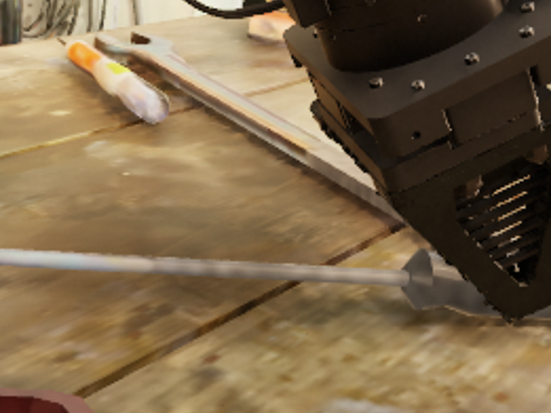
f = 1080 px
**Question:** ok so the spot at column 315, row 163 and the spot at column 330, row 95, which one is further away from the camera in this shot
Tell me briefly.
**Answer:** Probably the spot at column 315, row 163.

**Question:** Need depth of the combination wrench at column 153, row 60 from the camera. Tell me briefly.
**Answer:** Its depth is about 63.0cm.

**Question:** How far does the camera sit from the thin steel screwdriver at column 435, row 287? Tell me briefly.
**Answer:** Maybe 37.3cm.

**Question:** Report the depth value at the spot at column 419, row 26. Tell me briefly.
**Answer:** 31.7cm.

